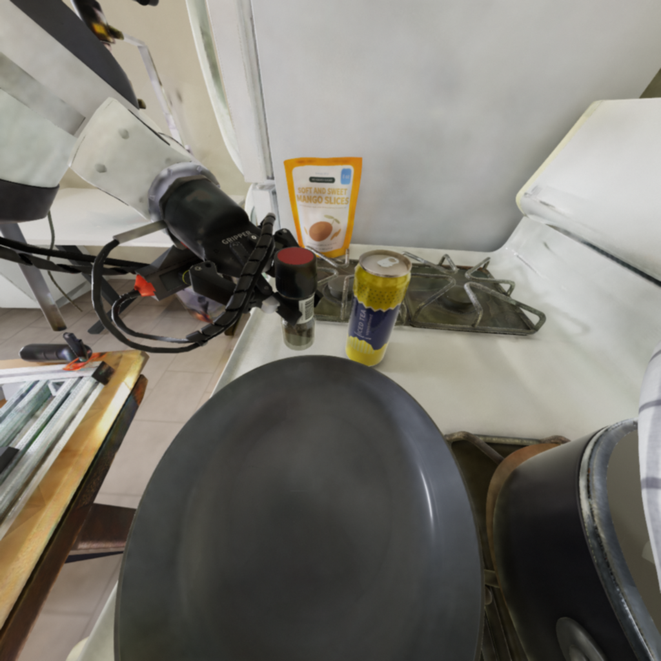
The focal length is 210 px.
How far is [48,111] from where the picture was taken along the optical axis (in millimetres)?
156

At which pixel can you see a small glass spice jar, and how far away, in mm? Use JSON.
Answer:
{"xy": [295, 337], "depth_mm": 252}

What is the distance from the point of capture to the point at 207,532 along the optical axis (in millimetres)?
147

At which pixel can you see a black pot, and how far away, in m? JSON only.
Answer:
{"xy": [541, 529], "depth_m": 0.107}

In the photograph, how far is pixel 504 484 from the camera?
0.153 metres

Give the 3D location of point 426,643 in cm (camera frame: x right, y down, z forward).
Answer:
(5.0, 16.4, 11.0)

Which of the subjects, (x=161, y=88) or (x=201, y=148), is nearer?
(x=161, y=88)

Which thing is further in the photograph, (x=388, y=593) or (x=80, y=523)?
(x=80, y=523)

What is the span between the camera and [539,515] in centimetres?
11.1

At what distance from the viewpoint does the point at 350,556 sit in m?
0.144

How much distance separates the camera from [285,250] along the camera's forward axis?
20.5 cm

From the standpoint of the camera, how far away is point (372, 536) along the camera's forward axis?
0.495ft

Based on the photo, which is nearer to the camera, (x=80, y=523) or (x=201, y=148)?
(x=80, y=523)

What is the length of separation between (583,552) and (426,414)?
90 millimetres

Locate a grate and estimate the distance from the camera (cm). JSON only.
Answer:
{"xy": [470, 437], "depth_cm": 20.6}

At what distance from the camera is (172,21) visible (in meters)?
1.003

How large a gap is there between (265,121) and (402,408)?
590 mm

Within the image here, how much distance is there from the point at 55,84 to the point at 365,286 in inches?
10.73

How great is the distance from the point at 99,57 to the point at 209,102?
1.571 meters

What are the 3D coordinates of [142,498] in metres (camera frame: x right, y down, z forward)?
(-0.114, 0.102, 0.128)
